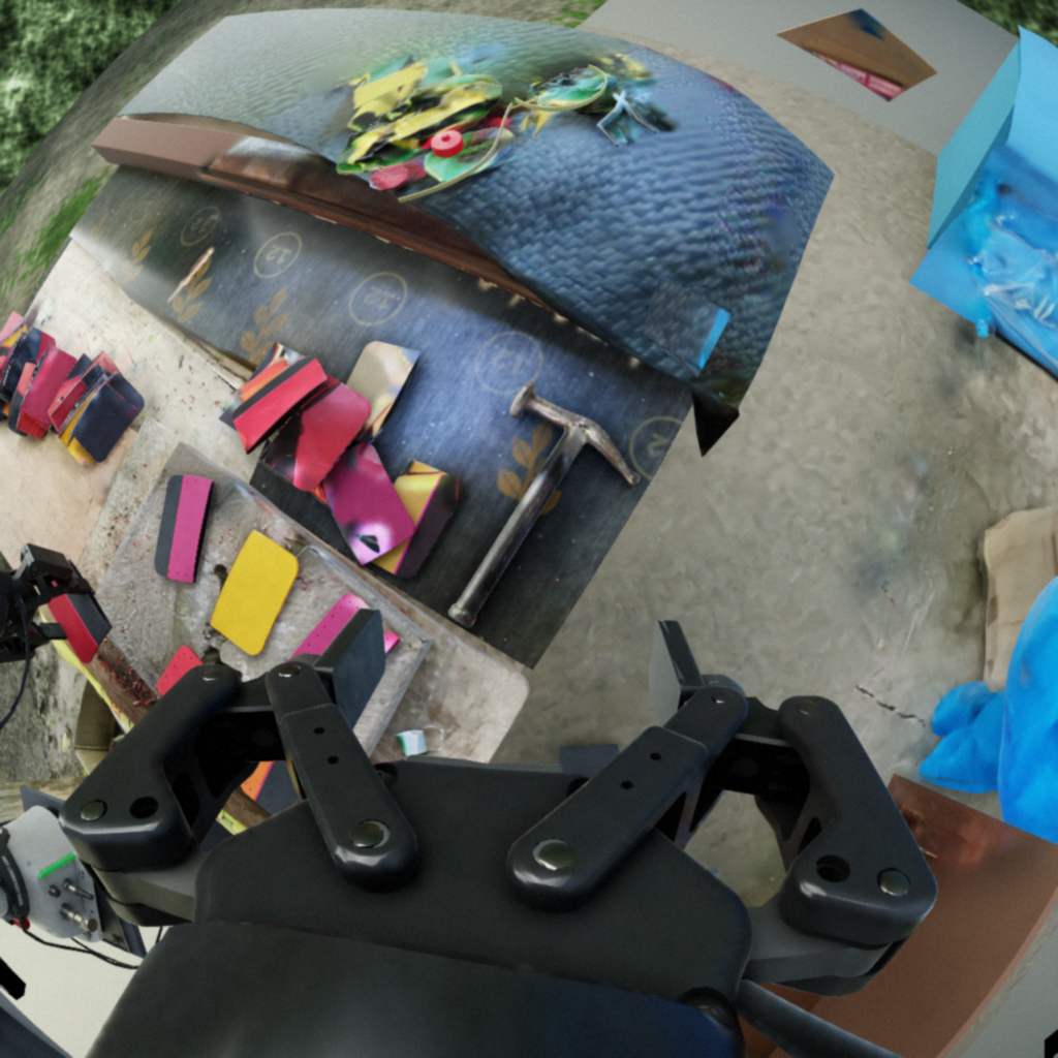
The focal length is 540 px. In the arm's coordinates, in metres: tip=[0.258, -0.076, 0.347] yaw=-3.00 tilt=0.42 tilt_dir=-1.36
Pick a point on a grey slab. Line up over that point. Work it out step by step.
Grey slab: at (452, 691)
Going straight down, the gripper lands at: (553, 609)
Offset right in the image ~ -0.092 m
Offset up in the image ~ -0.084 m
Image right, in the arm's axes = (cos(yaw), sin(yaw)) = (cos(-3.00), sin(-3.00)) = (-0.990, -0.141)
Image up, in the arm's axes = (-sin(yaw), cos(yaw)) = (0.141, -0.990)
Move = offset right * image right + offset up * image up = -0.092 * (-0.990, -0.141) + (-0.084) * (0.141, -0.990) = (0.079, 0.096) m
New position = tip + move = (0.258, -0.076) + (0.079, 0.096) = (0.337, 0.020) m
Length of the move = sqrt(0.079**2 + 0.096**2) = 0.124 m
Lined up to begin with (within 0.02 m)? 0.124 >= 0.02, so no
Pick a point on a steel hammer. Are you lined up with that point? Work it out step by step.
Steel hammer: at (558, 416)
Going straight down, the gripper lands at: (553, 609)
Offset right in the image ~ -0.002 m
Offset up in the image ~ 0.182 m
Image right, in the arm's axes = (cos(yaw), sin(yaw)) = (cos(-3.00), sin(-3.00)) = (-0.990, -0.141)
Image up, in the arm's axes = (-sin(yaw), cos(yaw)) = (0.141, -0.990)
Move = offset right * image right + offset up * image up = -0.002 * (-0.990, -0.141) + 0.182 * (0.141, -0.990) = (0.028, -0.180) m
New position = tip + move = (0.258, -0.076) + (0.028, -0.180) = (0.286, -0.256) m
Length of the move = sqrt(0.028**2 + (-0.180)**2) = 0.182 m
Lined up (within 0.02 m)? 0.182 >= 0.02, so no
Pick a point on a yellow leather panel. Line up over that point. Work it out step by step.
Yellow leather panel: at (241, 591)
Going straight down, the gripper lands at: (553, 609)
Offset right in the image ~ -0.309 m
Offset up in the image ~ -0.003 m
Image right, in the arm's axes = (cos(yaw), sin(yaw)) = (cos(-3.00), sin(-3.00)) = (-0.990, -0.141)
Image up, in the arm's axes = (-sin(yaw), cos(yaw)) = (0.141, -0.990)
Move = offset right * image right + offset up * image up = -0.309 * (-0.990, -0.141) + (-0.003) * (0.141, -0.990) = (0.305, 0.047) m
New position = tip + move = (0.258, -0.076) + (0.305, 0.047) = (0.563, -0.029) m
Length of the move = sqrt(0.305**2 + 0.047**2) = 0.309 m
Lined up to begin with (within 0.02 m)? 0.309 >= 0.02, so no
